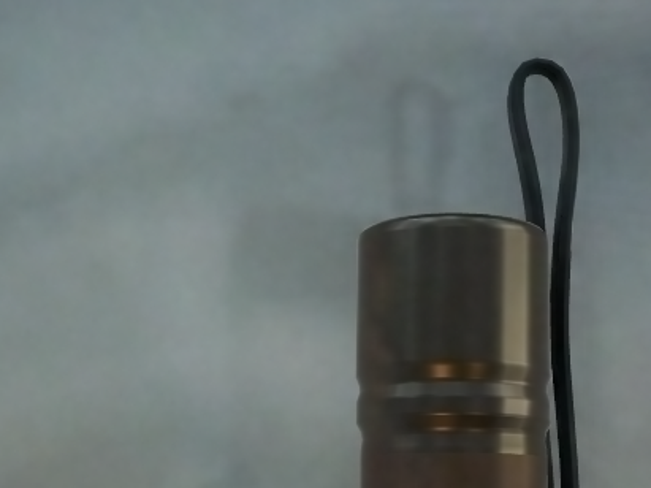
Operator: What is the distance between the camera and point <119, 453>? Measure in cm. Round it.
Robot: About 23 centimetres
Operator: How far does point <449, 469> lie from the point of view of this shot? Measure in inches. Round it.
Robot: About 7 inches
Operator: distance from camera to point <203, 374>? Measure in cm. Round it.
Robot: About 23 centimetres
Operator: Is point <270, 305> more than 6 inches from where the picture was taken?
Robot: Yes
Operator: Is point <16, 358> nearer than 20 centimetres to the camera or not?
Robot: No
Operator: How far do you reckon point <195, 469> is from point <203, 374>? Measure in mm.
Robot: About 16 millimetres
